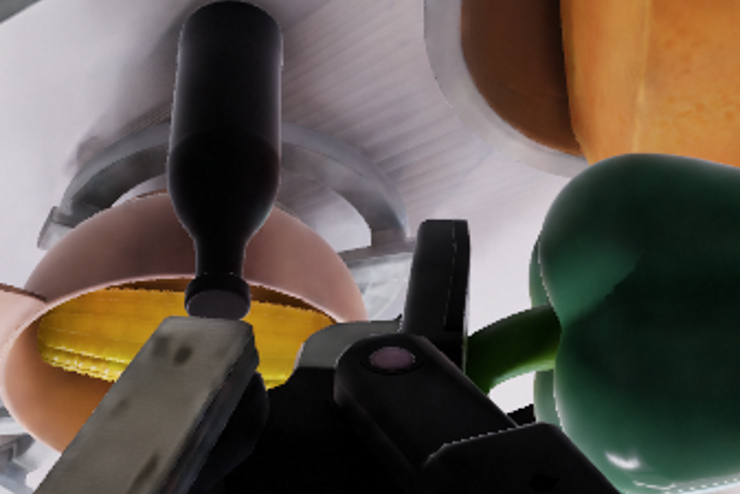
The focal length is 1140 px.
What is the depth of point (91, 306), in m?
0.376
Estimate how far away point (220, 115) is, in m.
0.317
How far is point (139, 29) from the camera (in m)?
0.357
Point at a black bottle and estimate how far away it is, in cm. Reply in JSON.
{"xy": [244, 121], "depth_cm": 31.7}
